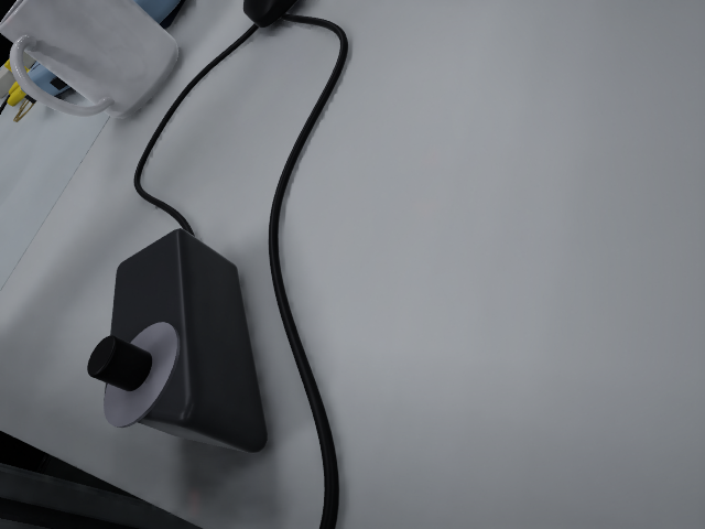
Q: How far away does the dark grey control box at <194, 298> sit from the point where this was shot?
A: 17.4 centimeters
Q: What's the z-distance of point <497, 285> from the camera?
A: 13.9 centimeters
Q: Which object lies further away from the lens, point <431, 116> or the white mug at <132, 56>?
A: the white mug at <132, 56>
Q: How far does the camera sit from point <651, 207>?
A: 12.5 centimeters
